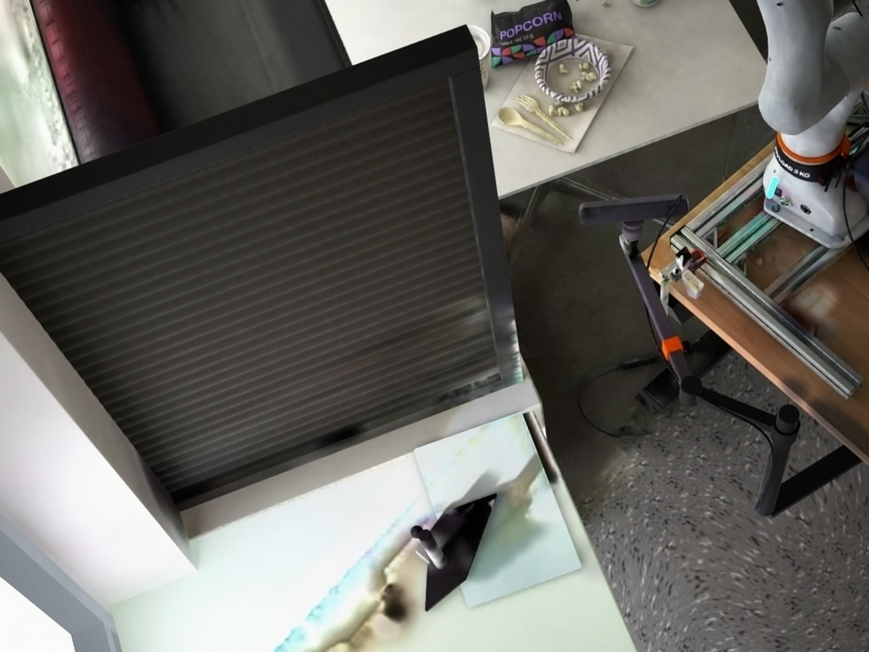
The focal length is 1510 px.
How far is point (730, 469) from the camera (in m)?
3.417
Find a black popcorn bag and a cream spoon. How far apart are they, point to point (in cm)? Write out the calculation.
Black popcorn bag: at (515, 38), depth ≈ 305.4 cm
Cream spoon: at (510, 116), depth ≈ 301.4 cm
Difference across the image ≈ 16.4 cm
Depth difference = 305.4 - 301.4 = 4.0 cm
Total distance = √(difference across the image² + depth difference²) = √(16.4² + 4.0²) = 16.9 cm
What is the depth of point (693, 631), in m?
3.262
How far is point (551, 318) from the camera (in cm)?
363.7
